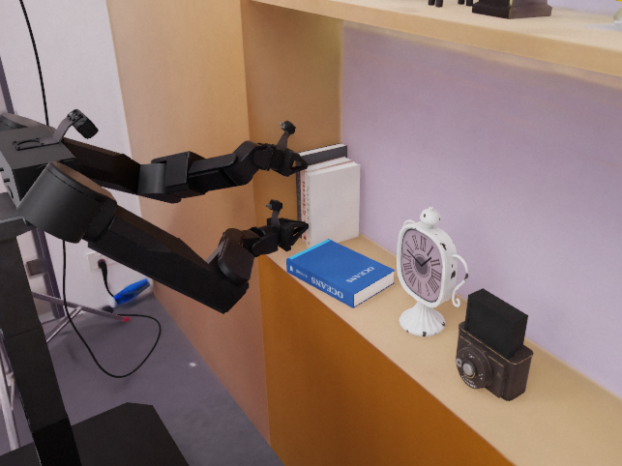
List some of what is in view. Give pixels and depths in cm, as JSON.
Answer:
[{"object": "blue book", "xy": [333, 263], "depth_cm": 155.9}]

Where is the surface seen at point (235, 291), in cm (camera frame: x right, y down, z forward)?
(-16.0, 12.5, 128.2)

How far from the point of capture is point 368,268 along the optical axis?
153.2 centimetres

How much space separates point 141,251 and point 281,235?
51.3cm

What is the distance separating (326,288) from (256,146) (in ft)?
1.317

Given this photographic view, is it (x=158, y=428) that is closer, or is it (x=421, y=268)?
(x=421, y=268)

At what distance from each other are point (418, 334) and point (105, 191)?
0.732 m

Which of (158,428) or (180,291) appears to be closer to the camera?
(180,291)

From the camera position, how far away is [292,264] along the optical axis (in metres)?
1.572

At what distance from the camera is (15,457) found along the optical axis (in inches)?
71.02

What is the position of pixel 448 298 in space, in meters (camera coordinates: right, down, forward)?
(0.307, 0.145, 1.286)

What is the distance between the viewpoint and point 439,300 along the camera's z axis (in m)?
1.266

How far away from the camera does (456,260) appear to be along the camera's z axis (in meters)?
1.239

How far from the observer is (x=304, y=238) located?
5.718 feet

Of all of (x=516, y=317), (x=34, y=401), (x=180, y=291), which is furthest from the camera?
(x=34, y=401)

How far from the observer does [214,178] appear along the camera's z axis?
1.527m

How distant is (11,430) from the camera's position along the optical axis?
6.638ft

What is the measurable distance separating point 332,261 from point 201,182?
0.400 m
